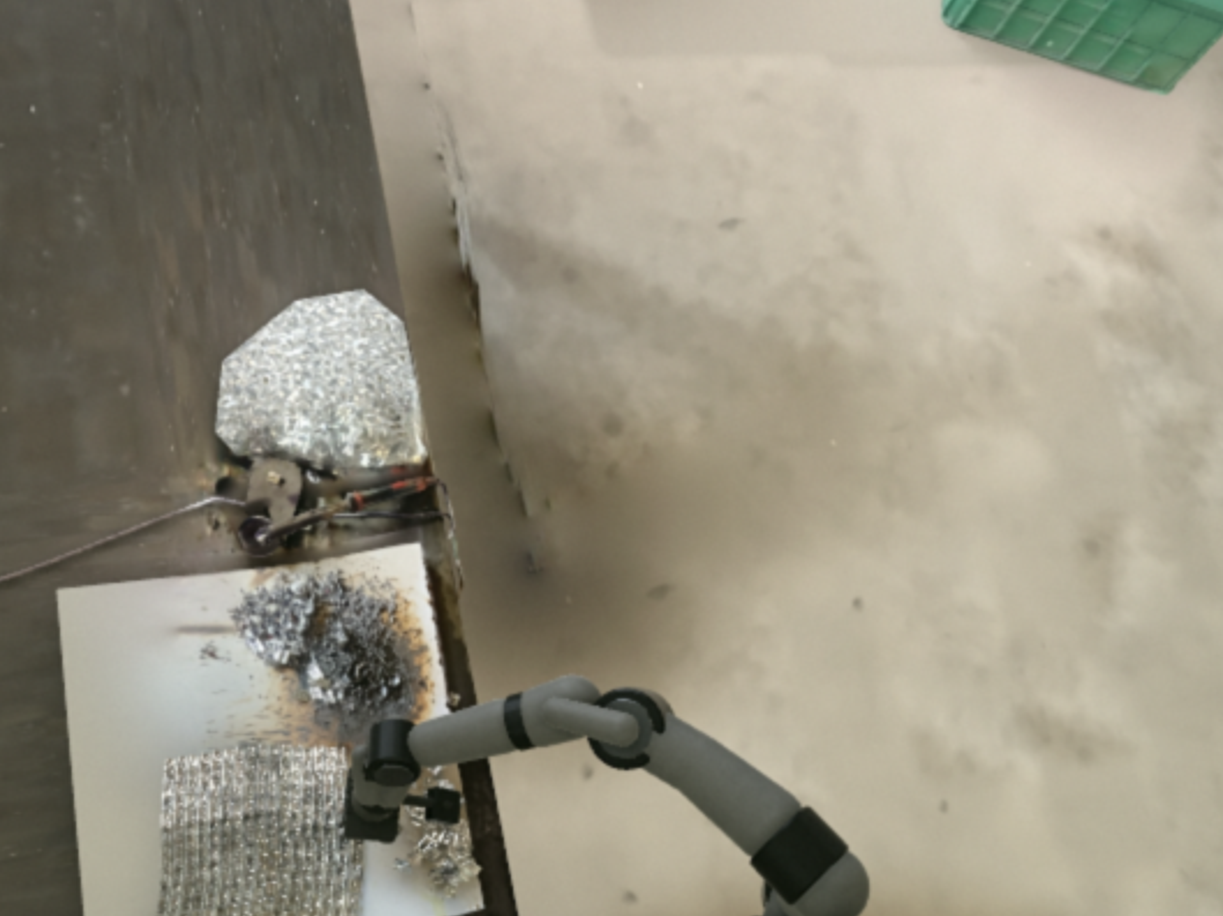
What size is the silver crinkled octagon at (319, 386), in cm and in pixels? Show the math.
Actual size ≈ 29.3 cm
Edges: (217, 402), (413, 372)
Apparent size = √((413 - 217)² + (402 - 372)²) = 198 px
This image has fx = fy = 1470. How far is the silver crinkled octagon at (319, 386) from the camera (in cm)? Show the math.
Depth = focal length × actual size / apparent size = 1470 × 29.3 / 198 = 217.5 cm
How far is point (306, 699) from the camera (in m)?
1.979
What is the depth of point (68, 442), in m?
2.070
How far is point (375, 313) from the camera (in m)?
2.240
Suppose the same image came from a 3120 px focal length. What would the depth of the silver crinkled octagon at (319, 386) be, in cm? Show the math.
Depth = focal length × actual size / apparent size = 3120 × 29.3 / 198 = 461.7 cm
